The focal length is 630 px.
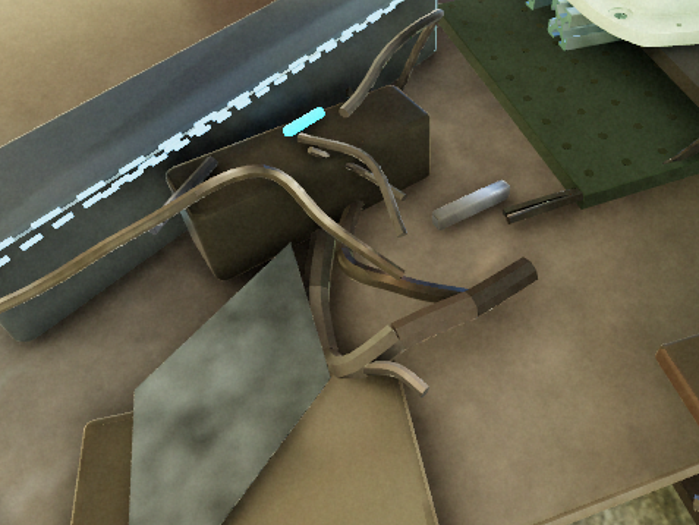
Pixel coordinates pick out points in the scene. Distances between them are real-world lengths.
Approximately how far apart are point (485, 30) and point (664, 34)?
0.132m

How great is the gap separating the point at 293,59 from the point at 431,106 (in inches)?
4.28

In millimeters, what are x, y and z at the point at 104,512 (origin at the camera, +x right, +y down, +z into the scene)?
(-87, 90, 250)

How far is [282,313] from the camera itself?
302mm

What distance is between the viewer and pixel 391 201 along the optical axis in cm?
29.4

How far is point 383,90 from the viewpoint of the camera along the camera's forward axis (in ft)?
1.187

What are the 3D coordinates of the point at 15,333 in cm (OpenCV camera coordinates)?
(-15.6, 3.2, 32.1)

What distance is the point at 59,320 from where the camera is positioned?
332mm

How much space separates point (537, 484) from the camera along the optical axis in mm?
262

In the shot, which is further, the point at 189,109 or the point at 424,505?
the point at 189,109

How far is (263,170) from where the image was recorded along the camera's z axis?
11.53 inches

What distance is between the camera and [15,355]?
32.6 centimetres

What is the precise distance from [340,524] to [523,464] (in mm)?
82

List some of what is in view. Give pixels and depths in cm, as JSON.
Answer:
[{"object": "sheet", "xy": [216, 392], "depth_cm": 27.7}]

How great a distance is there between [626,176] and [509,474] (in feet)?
0.607

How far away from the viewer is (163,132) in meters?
0.325
